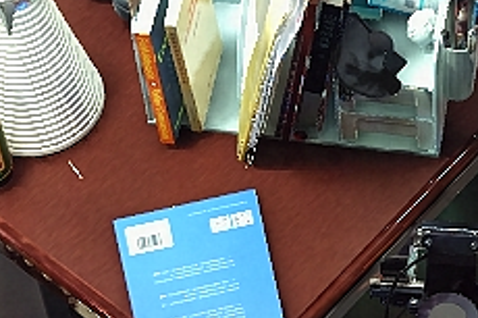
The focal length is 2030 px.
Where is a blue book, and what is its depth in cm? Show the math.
Position in the image: (215, 244)
Endpoints: (130, 302), (271, 271)
Size in the image = √((271 − 130)² + (302 − 271)²) = 144 px
Physical size ≈ 16.5 cm
Depth = focal length × physical size / size in the image = 2030 × 16.5 / 144 = 232.6 cm
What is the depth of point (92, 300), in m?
2.343
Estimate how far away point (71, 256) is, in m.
2.384
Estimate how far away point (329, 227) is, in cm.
237.9
